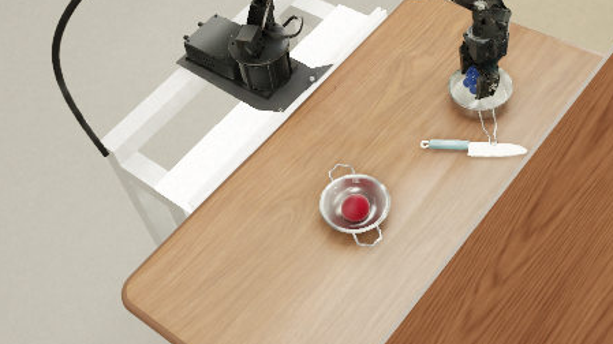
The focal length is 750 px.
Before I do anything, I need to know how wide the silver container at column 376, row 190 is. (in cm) 9.8 cm.
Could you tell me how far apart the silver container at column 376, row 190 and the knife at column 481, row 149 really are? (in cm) 17.1 cm.
